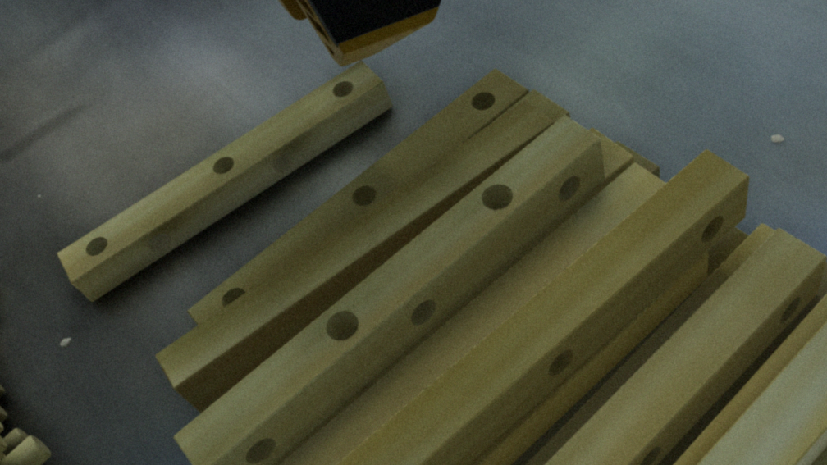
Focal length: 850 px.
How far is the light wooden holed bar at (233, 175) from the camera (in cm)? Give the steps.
Actual span ≈ 13.3 cm
Edges: (69, 280), (383, 81)
Span in pixels = √((383 - 69)² + (280 - 81)²) = 372 px
Distance = focal length × actual span / span in pixels = 850 × 13.3 / 372 = 30.4 cm
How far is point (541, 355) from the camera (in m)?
0.206
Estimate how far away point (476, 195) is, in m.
0.237
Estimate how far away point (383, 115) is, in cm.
33.2
